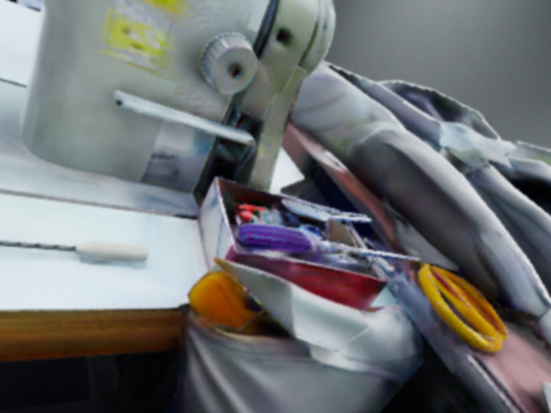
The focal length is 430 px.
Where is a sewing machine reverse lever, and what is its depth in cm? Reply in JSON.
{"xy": [230, 125], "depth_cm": 38.0}
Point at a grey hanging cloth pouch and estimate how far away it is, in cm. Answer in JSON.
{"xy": [214, 397], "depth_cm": 30.8}
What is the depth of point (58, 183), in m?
0.33
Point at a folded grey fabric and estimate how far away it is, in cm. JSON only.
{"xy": [416, 199], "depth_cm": 50.6}
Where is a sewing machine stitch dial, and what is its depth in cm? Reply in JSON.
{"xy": [219, 57], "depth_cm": 32.3}
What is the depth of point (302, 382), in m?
0.34
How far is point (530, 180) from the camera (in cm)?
81.5
